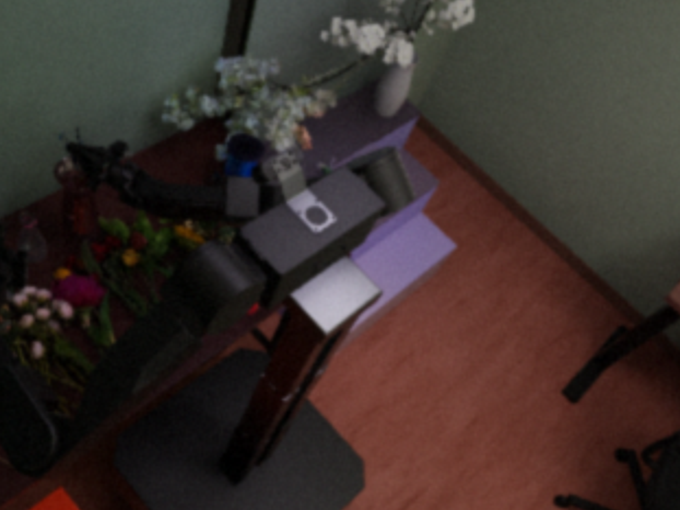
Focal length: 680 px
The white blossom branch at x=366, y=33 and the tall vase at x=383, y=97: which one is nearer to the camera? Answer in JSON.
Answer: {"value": "white blossom branch"}
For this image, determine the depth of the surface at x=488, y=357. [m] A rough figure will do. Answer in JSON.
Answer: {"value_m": 2.8}
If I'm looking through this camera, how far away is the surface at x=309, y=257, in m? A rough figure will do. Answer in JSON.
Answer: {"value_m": 1.1}
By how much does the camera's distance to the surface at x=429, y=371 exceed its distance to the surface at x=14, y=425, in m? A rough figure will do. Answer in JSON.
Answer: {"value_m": 1.7}
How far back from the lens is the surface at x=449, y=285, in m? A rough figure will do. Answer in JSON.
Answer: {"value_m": 3.0}
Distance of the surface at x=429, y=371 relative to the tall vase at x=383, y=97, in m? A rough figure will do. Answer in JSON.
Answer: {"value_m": 1.1}
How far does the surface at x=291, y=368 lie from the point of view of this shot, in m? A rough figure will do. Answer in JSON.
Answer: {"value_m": 1.4}
